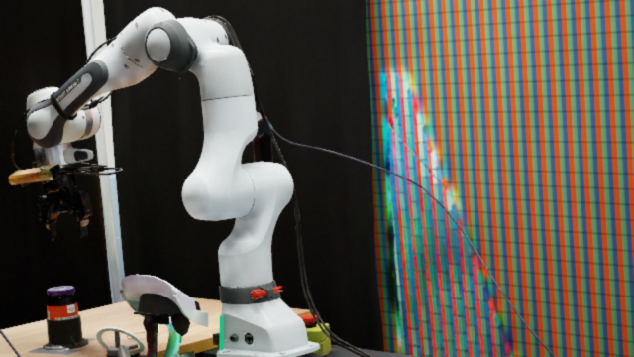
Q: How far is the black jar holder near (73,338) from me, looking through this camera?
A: 3.36 metres
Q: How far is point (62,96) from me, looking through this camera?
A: 3.13 metres
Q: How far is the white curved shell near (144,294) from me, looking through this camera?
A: 2.95 metres
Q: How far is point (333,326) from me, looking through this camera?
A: 3.78 metres
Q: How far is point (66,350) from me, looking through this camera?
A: 3.34 metres
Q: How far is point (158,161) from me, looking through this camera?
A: 4.04 metres
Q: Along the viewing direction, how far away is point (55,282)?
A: 4.11 metres
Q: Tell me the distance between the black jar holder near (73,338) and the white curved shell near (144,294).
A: 0.49 metres
